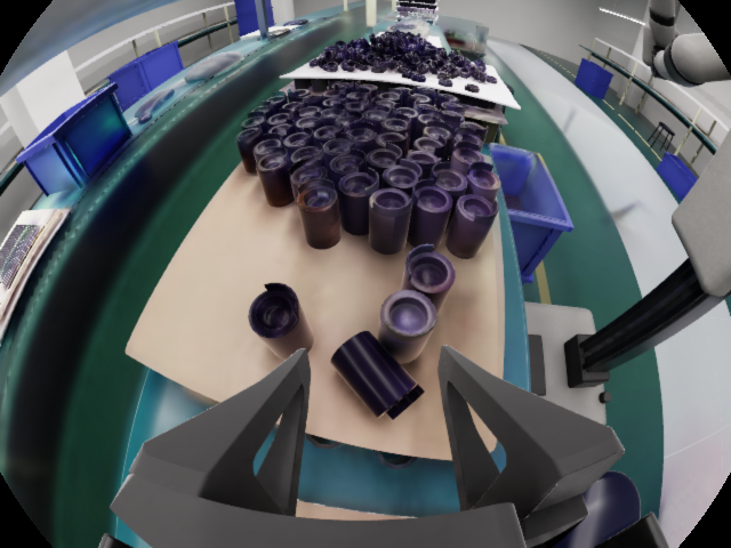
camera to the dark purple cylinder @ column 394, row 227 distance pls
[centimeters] That's 19.6 centimeters.
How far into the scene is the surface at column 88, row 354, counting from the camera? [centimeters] About 23.2 centimeters.
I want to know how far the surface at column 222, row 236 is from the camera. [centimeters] About 23.8 centimeters from the camera.
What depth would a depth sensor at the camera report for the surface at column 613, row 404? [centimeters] The surface at column 613, row 404 sits about 79.4 centimeters away.
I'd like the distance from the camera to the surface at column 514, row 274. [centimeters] Roughly 28.7 centimeters from the viewpoint.
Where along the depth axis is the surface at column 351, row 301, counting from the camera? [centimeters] 20.2 centimeters or so.
